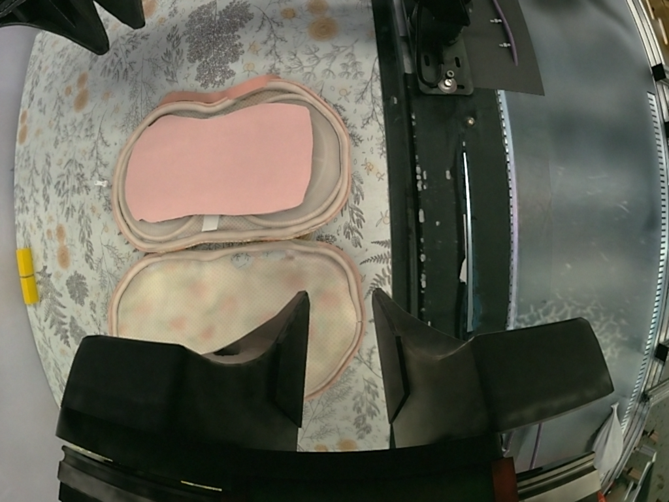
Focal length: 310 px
Q1. Depth of the white bag at column 607, row 453 from the viewer? In millimeters, please.
A1. 325 millimetres

Q2. Measure how far the white bag at column 607, row 453 and the yellow block at column 23, row 254 are from each other. In millimeters, please.
A2. 1150 millimetres

Q3. For this image, is the camera closer to the point at column 531, row 207 or not, when compared with the point at column 462, row 391? Return a boolean.
A3. false

Q4. How far into the scene is the yellow block at column 23, row 254, counting from the camera? In millimeters, please.
A4. 360 millimetres

Q5. Based on this photo, what's the distance between the point at column 531, row 207 and the point at column 526, row 297? In millimeters, please.
A5. 116 millimetres

Q6. which one closer to camera, the point at column 315, row 433 or the point at column 404, row 58?
A6. the point at column 404, row 58

